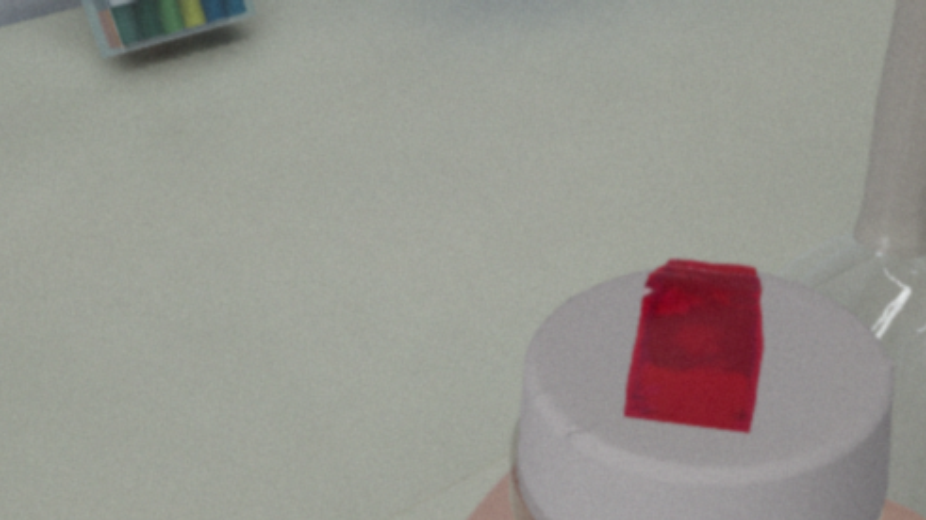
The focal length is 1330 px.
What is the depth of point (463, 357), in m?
0.415
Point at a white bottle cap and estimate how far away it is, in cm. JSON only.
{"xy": [708, 468], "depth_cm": 12.2}
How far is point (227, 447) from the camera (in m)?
0.379
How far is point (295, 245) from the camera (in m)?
0.469
